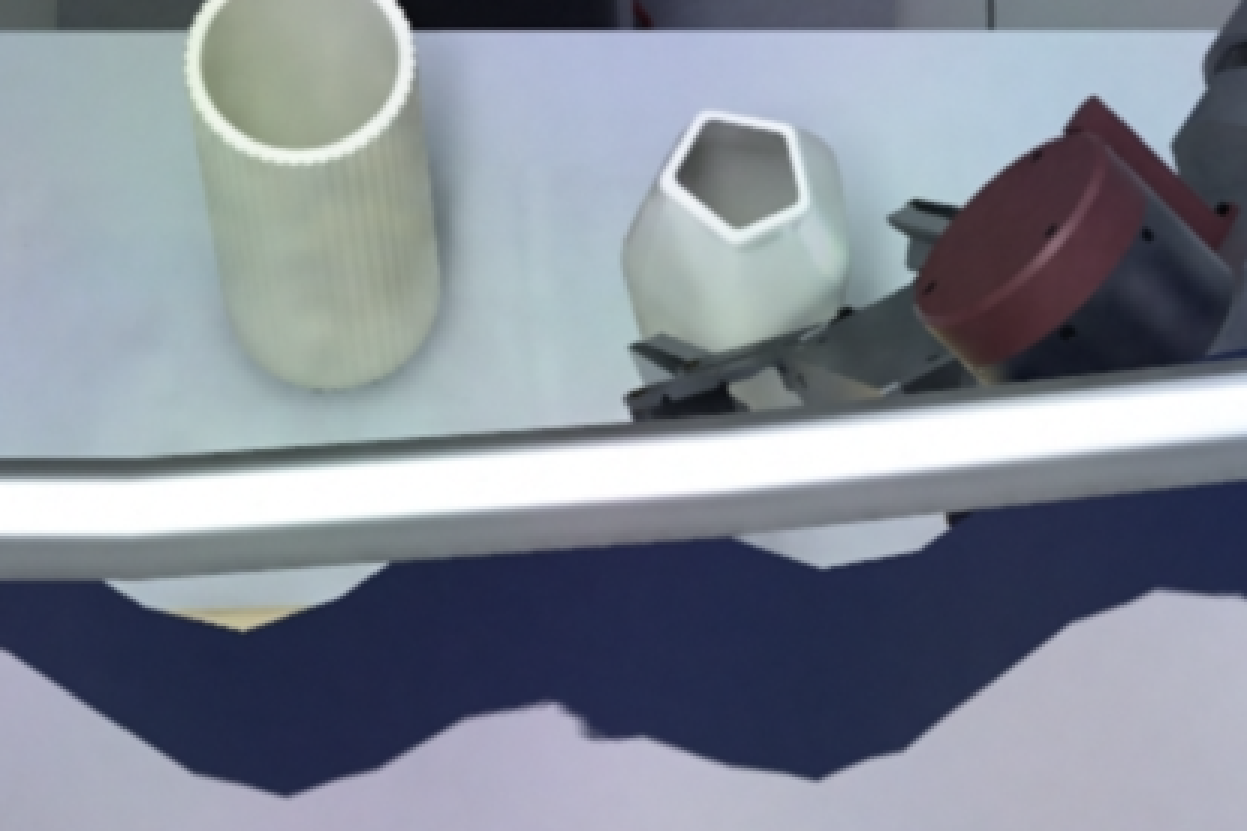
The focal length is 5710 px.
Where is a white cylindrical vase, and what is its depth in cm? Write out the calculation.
Position in the image: (305, 236)
Edges: (205, 191), (427, 154)
Span in pixels = sqrt((427 - 205)^2 + (191 - 154)^2) = 225 px
Real span ≈ 7.6 cm
Distance = focal length * real span / span in pixels = 5710 * 7.6 / 225 = 192.9 cm
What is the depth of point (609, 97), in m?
2.107
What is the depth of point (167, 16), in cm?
286.9
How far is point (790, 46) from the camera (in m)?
2.118
